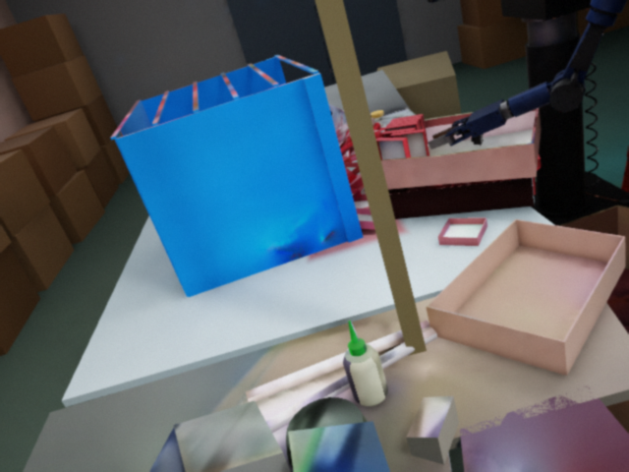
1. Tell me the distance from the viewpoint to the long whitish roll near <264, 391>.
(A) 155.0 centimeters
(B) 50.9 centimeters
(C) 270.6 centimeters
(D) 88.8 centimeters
(D) 88.8 centimeters
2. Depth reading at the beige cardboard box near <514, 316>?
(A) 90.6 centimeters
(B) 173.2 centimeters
(A) 90.6 centimeters
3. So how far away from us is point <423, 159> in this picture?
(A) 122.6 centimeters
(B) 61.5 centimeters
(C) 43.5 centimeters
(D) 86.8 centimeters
(A) 122.6 centimeters
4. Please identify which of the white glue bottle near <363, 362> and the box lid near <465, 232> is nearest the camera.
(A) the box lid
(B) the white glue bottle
(B) the white glue bottle
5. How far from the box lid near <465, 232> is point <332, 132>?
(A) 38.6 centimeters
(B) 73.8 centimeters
(A) 38.6 centimeters
